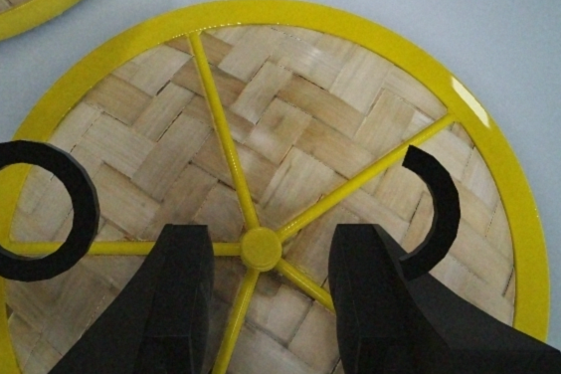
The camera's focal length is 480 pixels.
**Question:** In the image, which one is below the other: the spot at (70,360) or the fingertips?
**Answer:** The spot at (70,360)

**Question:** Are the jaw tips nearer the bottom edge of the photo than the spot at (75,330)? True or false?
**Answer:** False

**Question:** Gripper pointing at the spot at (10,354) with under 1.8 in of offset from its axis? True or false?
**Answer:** False

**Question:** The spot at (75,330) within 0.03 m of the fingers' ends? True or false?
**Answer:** False

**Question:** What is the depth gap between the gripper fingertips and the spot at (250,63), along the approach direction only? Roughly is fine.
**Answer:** 7 cm

